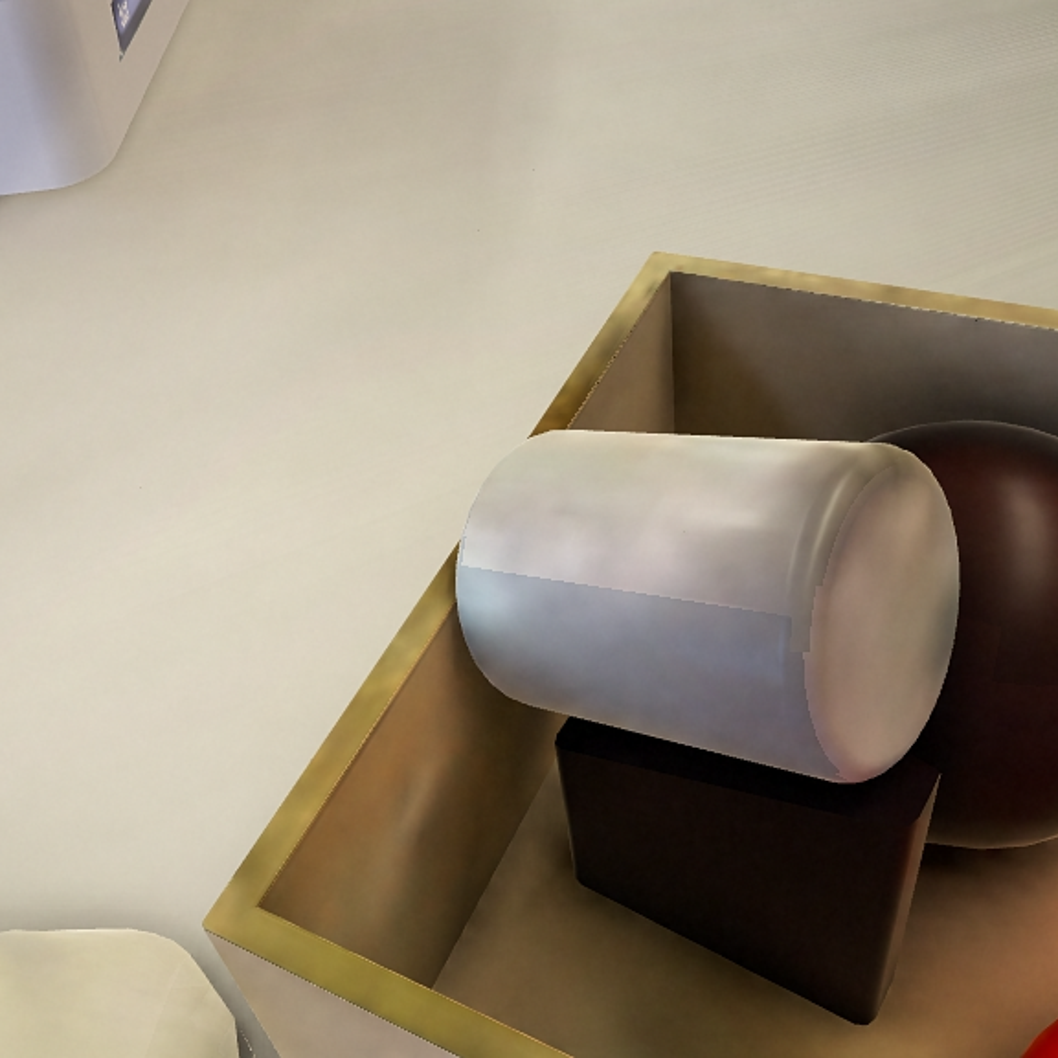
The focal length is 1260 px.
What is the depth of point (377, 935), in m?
0.154
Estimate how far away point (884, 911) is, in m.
0.140
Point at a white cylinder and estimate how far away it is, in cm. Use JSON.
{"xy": [766, 546], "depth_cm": 11.9}
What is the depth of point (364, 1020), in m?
0.119
